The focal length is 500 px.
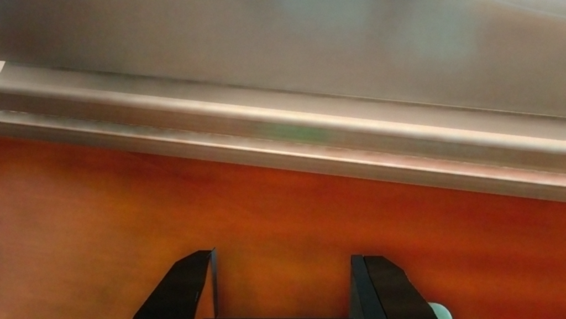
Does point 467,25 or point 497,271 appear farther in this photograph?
point 497,271

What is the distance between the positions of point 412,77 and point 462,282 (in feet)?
0.247

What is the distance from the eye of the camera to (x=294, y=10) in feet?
0.420

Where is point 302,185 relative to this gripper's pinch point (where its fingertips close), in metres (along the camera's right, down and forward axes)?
(0.008, -0.028, 0.032)

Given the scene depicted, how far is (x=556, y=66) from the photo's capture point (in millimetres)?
133

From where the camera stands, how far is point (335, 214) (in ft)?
0.604

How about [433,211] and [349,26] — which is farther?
[433,211]

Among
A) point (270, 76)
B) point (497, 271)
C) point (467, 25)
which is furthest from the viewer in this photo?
point (497, 271)

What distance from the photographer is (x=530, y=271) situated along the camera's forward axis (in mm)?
173

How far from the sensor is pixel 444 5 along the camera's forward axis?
0.395 ft

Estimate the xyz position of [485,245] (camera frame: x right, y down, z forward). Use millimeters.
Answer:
(72, 31, 178)

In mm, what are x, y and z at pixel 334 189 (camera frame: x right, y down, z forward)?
(20, 11, 189)

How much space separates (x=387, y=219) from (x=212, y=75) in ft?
0.268

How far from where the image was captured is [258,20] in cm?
13.3

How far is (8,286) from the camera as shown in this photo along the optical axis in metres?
0.172

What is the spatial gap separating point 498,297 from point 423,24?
3.90 inches

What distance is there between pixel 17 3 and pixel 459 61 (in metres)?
0.124

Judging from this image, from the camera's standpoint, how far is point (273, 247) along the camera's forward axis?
0.178 metres

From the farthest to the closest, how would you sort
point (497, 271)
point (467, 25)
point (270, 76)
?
point (497, 271) → point (270, 76) → point (467, 25)

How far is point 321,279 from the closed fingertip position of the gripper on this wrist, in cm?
2.1

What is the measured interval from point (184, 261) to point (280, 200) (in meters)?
0.053

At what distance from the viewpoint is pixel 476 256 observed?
0.578 ft

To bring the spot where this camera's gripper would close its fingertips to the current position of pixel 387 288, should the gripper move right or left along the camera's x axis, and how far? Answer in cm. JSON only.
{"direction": "right", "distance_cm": 2.9}

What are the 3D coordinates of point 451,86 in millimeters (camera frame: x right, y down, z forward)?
(49, -21, 146)

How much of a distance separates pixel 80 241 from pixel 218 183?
0.175ft

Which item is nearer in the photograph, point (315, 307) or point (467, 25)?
point (467, 25)

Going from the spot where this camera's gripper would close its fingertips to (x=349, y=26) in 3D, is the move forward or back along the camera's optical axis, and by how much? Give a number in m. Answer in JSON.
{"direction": "back", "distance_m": 0.027}
